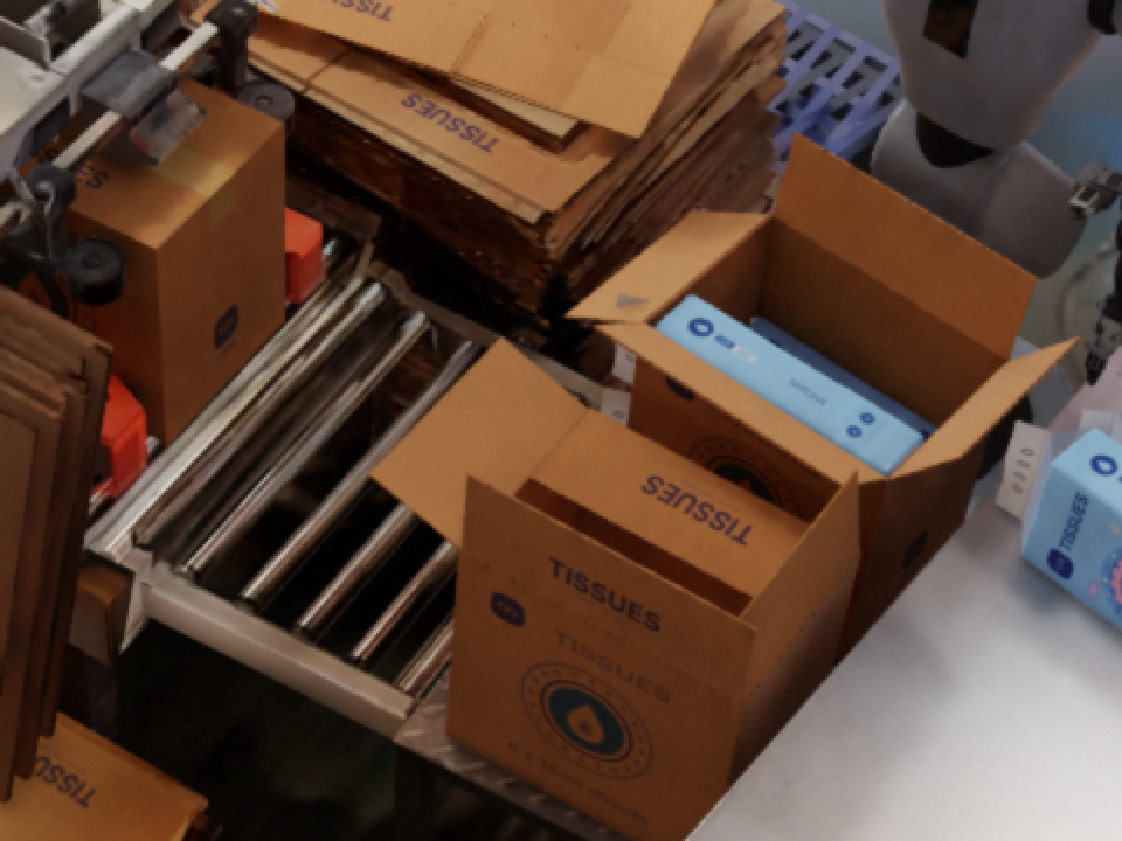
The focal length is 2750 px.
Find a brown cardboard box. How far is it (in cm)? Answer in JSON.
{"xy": [590, 564], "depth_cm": 285.0}
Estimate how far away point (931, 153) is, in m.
3.43
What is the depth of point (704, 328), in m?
3.23
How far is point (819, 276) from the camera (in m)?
3.38
